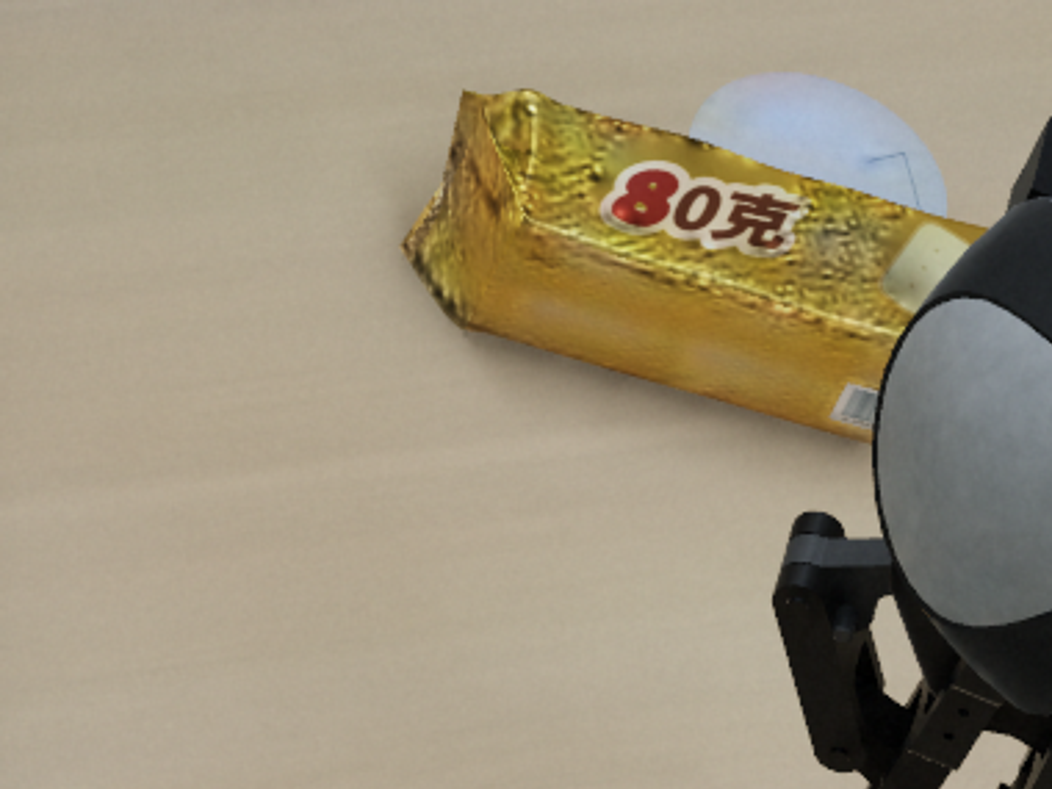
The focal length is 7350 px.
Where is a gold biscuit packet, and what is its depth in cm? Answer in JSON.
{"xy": [782, 339], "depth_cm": 201.9}
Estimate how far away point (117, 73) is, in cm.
204.6
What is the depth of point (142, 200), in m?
2.019
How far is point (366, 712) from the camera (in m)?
1.933
